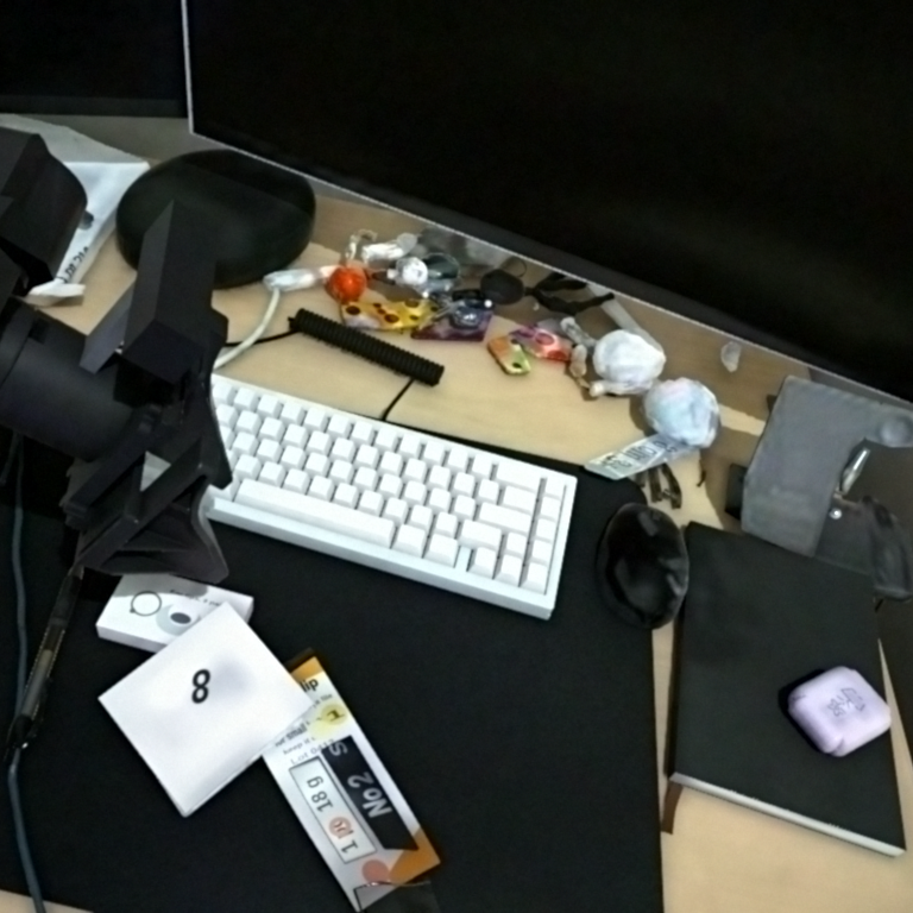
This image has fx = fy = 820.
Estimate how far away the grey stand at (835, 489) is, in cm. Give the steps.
Real size ≈ 13.1 cm
Endpoints: (815, 558), (863, 397)
Size in pixels = √((863 − 815)² + (558 − 397)²) = 168 px
Distance = focal length × real size / size in pixels = 820 × 13.1 / 168 = 63.9 cm
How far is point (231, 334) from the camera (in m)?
0.755
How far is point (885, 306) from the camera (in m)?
0.604
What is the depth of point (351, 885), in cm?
44.4
